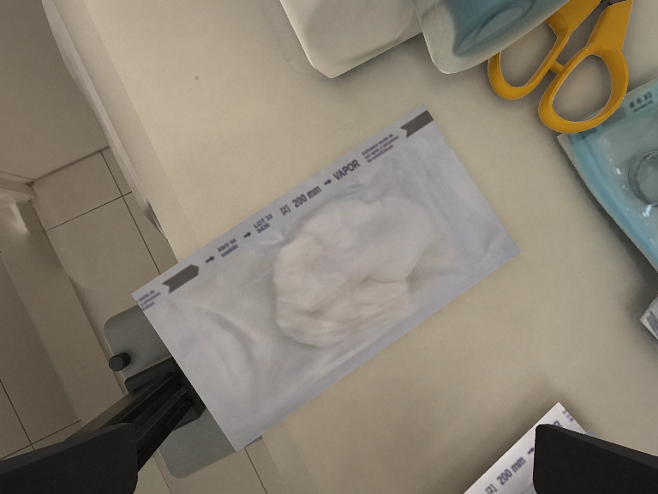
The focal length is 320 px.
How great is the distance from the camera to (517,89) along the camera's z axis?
0.524ft

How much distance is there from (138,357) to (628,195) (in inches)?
38.35

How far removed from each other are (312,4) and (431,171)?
9.4 cm

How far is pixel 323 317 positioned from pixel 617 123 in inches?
7.29

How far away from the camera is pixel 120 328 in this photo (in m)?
0.821

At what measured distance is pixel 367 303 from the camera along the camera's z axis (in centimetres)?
15.9

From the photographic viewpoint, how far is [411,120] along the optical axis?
0.168 metres

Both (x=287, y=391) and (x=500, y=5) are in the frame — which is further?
(x=287, y=391)

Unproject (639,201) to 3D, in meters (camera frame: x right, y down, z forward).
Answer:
(0.165, -0.024, 0.168)

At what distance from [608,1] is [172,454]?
1.082 metres

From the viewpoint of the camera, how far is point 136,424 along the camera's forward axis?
57.0 cm

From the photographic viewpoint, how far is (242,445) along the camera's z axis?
0.161 meters

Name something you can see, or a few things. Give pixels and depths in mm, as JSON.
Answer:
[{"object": "yellow scissors", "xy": [613, 21], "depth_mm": 163}, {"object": "white gauze pouch", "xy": [418, 213], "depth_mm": 163}]

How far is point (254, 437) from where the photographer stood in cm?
16.2

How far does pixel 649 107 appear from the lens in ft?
0.552

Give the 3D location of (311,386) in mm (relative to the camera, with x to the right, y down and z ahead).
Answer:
(-9, 72, 163)

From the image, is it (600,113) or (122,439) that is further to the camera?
(600,113)

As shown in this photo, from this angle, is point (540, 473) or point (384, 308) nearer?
point (540, 473)
